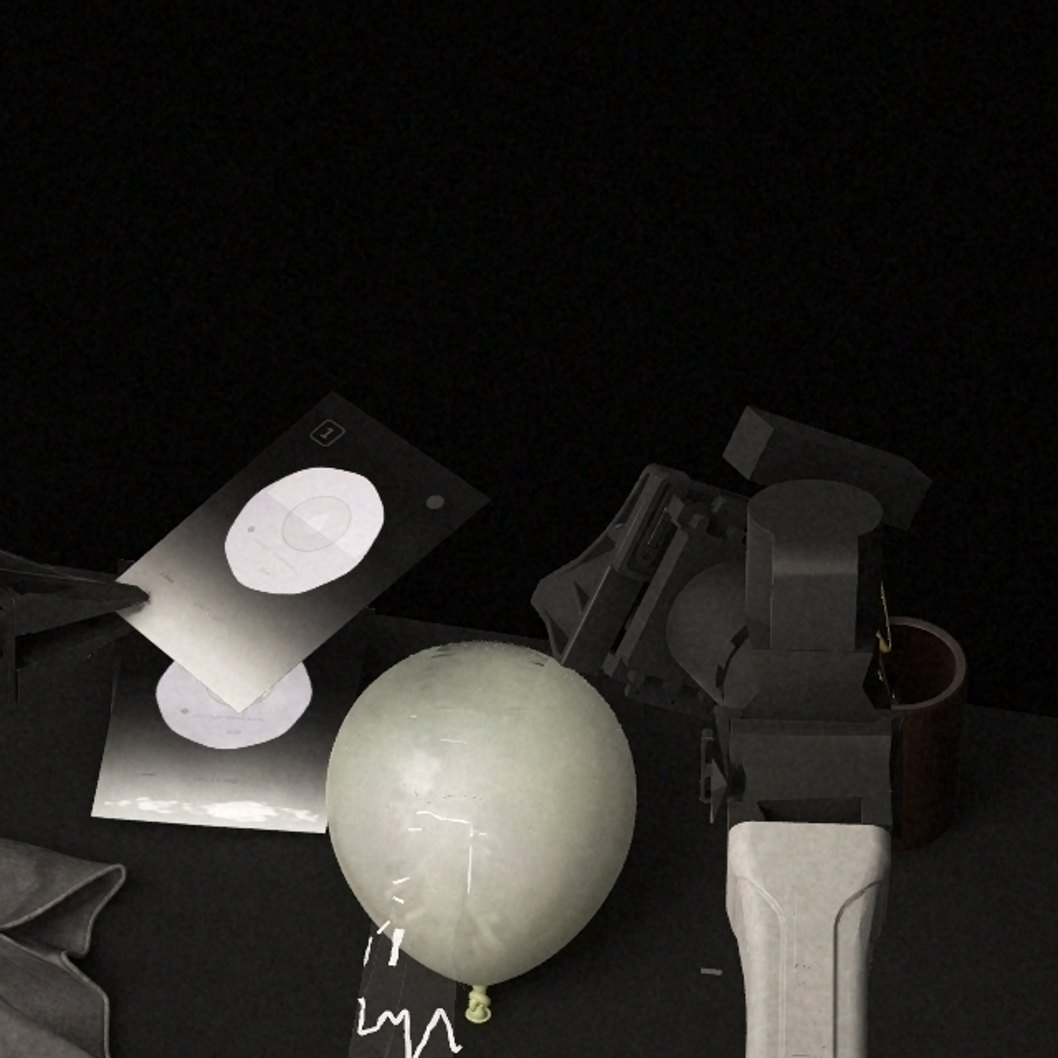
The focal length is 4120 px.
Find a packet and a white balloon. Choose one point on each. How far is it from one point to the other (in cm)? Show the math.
Packet: at (283, 590), depth ~ 203.4 cm
White balloon: at (574, 847), depth ~ 212.5 cm
Difference in the image plane ~ 19.7 cm
Depth difference = 212.5 - 203.4 = 9.1 cm
Straight-line distance = sqrt(difference in the image plane**2 + depth difference**2) = sqrt(19.7**2 + 9.1**2) = 21.7 cm
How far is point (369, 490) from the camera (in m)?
2.061
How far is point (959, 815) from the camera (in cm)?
229.4
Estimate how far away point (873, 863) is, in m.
1.651
